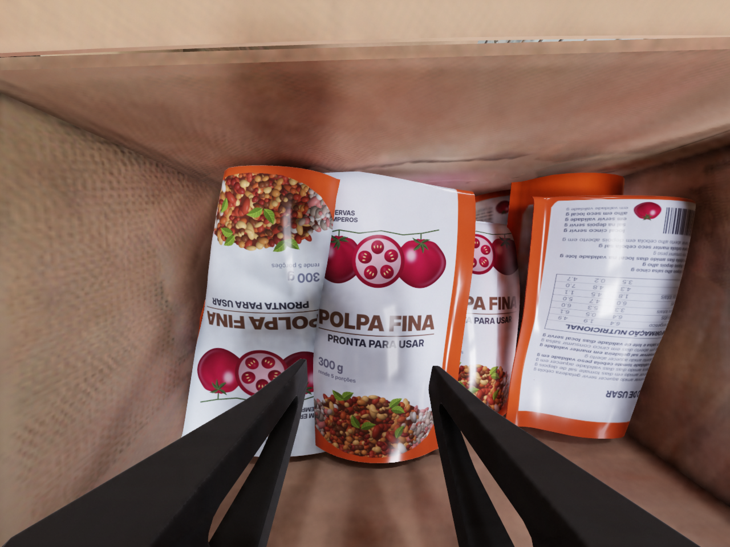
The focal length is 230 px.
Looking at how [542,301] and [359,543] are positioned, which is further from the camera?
[542,301]

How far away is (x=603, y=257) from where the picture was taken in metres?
0.131

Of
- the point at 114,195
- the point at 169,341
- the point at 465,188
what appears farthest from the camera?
the point at 465,188

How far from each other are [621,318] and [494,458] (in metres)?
0.142

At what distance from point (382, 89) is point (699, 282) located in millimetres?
208

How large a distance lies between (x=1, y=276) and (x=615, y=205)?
25.3 centimetres

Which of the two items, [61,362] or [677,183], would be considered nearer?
[61,362]

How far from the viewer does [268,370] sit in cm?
14.0

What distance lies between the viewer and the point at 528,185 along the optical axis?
0.174m

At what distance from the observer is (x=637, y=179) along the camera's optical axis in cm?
16.6

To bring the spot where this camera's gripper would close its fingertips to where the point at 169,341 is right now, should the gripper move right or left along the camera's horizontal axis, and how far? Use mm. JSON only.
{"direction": "left", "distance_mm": 109}

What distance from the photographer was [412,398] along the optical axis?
13.6 centimetres

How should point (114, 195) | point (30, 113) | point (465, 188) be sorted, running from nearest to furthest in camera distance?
point (30, 113), point (114, 195), point (465, 188)

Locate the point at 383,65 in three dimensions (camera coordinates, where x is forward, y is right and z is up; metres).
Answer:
(0.061, 0.005, 0.055)

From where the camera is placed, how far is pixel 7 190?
6.7cm

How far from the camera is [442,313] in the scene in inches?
5.44

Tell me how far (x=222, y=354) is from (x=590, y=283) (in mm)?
222

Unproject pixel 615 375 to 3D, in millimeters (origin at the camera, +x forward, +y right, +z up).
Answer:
(144, 156, -63)

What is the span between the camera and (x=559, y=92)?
7.4cm

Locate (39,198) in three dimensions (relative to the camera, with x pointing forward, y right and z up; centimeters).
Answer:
(7.4, -10.4, 2.4)

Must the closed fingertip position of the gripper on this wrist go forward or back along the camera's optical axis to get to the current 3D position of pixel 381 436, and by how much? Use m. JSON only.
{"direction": "forward", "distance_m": 0.031}

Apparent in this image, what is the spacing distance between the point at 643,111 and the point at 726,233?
0.341 feet

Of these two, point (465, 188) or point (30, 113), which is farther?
point (465, 188)

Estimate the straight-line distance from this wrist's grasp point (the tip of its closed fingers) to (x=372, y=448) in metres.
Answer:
0.067

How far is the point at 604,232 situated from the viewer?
0.425 ft

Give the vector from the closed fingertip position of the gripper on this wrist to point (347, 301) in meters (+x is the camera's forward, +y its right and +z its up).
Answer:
(0.030, -0.012, 0.029)
